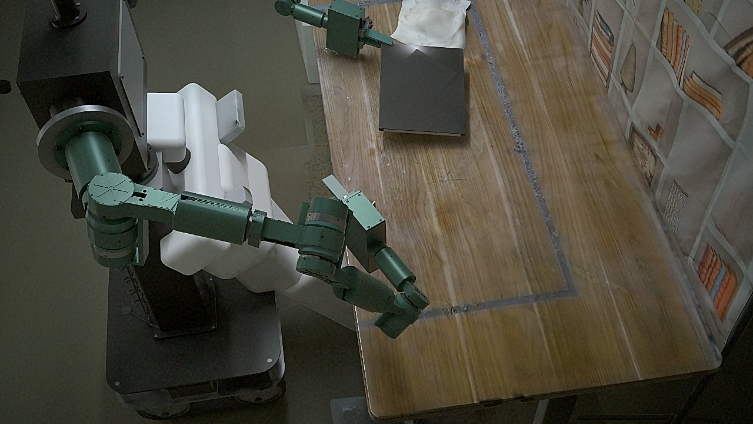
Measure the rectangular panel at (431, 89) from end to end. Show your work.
Real span ≈ 21.8 cm
Edges: (379, 88), (464, 91)
Span in the image = √((464 - 379)² + (91 - 88)²) = 85 px
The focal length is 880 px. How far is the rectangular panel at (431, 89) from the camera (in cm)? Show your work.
Depth = focal length · real span / span in the image = 880 · 21.8 / 85 = 225.7 cm
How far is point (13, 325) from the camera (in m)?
2.92
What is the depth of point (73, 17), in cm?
161.4
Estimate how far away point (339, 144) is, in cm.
220.6
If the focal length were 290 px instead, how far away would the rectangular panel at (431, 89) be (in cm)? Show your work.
Depth = focal length · real span / span in the image = 290 · 21.8 / 85 = 74.4 cm
